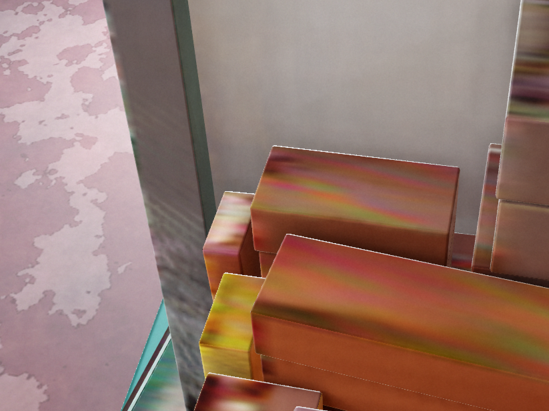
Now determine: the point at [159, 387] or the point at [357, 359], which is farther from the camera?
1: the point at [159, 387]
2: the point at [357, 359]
1: the point at [159, 387]
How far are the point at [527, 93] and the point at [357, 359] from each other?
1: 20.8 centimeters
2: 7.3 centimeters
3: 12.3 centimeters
2: 7.3 centimeters
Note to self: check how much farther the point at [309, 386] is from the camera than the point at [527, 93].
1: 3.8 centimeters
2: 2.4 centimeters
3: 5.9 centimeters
1: 3.8 centimeters
